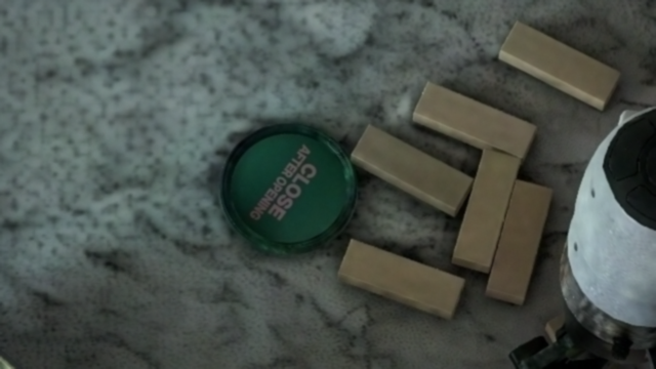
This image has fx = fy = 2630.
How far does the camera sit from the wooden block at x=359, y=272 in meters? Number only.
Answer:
1.6
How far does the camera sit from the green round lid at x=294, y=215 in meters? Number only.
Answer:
1.6
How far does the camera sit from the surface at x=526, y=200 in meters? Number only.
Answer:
1.6
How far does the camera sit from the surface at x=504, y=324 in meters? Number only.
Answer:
1.6
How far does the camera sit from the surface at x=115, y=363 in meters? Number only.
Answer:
1.6
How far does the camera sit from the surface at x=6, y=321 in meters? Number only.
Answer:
1.6
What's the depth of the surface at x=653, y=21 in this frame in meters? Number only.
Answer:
1.7
